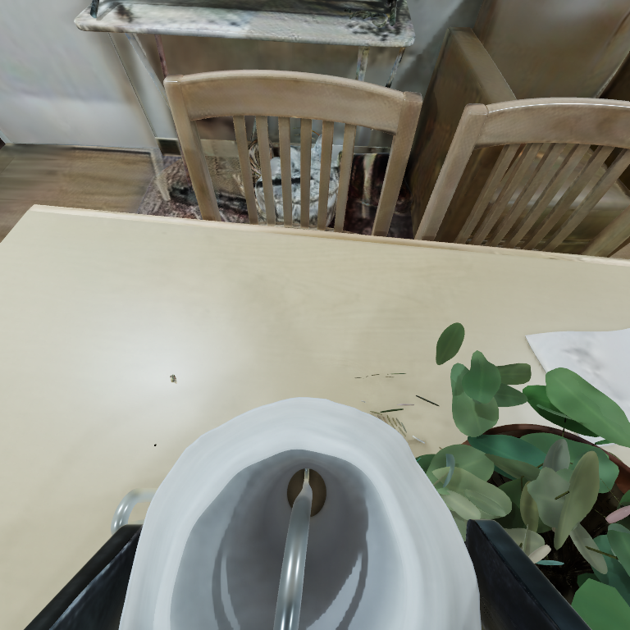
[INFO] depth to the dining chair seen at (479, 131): 20.3 in
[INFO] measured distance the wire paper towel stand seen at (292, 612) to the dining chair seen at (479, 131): 26.3 in
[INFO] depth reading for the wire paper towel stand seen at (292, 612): 2.2 in
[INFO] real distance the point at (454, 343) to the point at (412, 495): 7.2 in
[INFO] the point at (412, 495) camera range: 2.6 in
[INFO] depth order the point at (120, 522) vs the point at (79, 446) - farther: The point at (79, 446)
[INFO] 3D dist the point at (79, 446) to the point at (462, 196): 46.4 in
